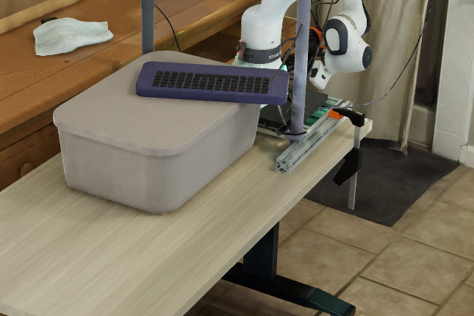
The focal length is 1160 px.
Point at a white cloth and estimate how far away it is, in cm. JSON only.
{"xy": [73, 29], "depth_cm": 329.4}
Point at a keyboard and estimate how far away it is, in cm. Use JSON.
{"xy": [223, 87], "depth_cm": 286.5}
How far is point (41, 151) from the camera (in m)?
3.064
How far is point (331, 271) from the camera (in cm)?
388.6
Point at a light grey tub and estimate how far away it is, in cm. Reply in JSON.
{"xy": [121, 151], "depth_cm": 266.8}
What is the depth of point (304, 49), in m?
2.901
